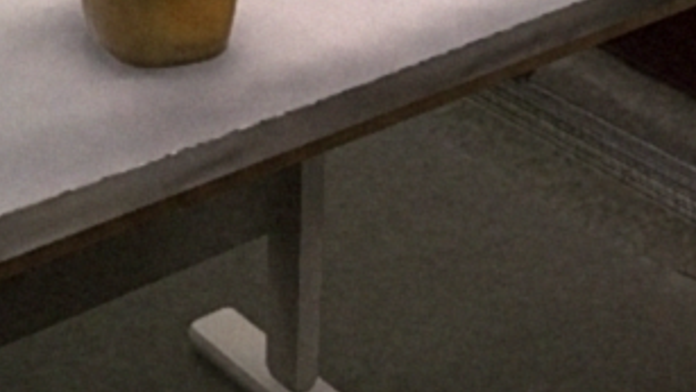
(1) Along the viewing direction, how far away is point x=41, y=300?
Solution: 1.26 metres
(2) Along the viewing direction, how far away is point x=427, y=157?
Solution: 2.00 metres
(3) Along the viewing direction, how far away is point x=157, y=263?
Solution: 1.33 metres
